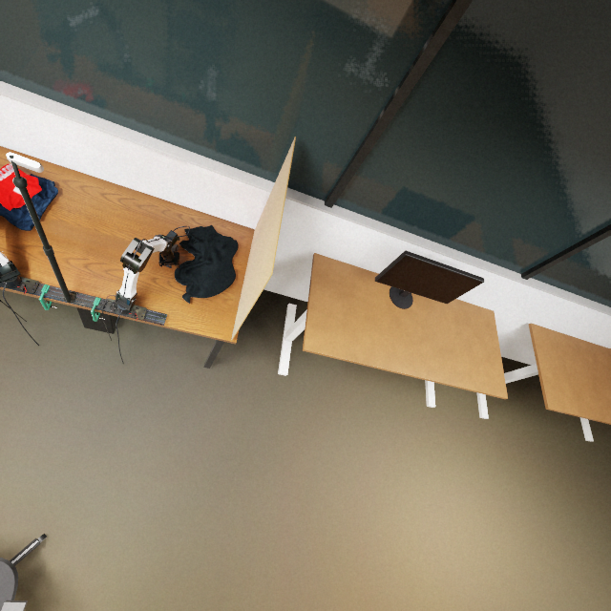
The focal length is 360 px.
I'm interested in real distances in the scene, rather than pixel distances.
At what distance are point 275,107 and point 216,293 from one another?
1016 mm

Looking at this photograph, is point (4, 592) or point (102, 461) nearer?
point (4, 592)

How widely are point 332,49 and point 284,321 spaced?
1.994m

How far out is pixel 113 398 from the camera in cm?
236.9

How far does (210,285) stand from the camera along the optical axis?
6.910 ft

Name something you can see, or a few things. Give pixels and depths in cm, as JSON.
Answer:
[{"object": "black crumpled garment", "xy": [216, 271], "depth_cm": 215.8}]

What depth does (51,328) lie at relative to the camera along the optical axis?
7.875 ft

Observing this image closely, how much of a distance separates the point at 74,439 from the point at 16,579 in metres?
0.758

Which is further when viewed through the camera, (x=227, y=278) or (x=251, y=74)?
(x=227, y=278)

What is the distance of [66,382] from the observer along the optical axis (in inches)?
90.92

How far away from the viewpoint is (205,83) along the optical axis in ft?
5.441

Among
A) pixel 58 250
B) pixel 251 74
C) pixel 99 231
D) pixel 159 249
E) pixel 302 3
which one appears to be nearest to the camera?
pixel 302 3

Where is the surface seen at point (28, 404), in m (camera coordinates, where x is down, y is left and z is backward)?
(0.593, 1.665, -2.191)

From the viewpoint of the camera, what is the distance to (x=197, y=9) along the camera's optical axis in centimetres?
140.4

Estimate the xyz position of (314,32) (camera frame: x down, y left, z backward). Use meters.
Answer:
(-1.072, -0.036, -1.435)

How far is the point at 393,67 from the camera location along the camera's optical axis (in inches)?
59.71

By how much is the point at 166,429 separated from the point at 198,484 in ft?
1.343

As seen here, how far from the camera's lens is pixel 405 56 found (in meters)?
1.477
